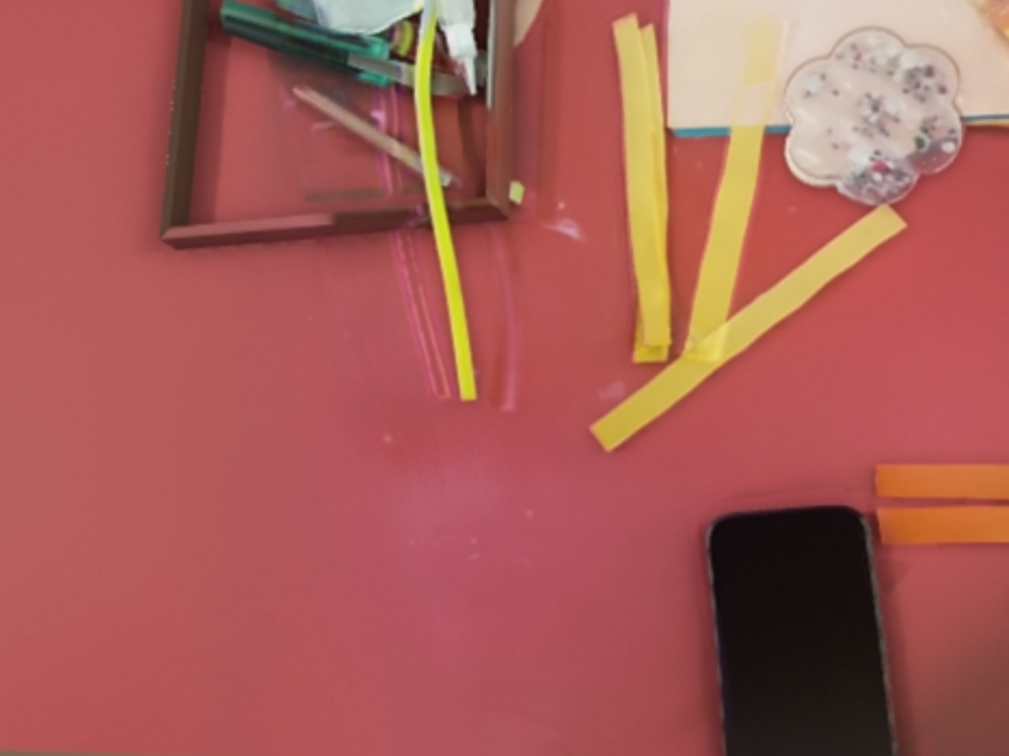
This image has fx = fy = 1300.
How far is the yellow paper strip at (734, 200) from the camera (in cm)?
78.7
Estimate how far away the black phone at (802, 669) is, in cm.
67.7
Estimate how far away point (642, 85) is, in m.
0.797
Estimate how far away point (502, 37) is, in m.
0.813
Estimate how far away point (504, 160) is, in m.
0.804
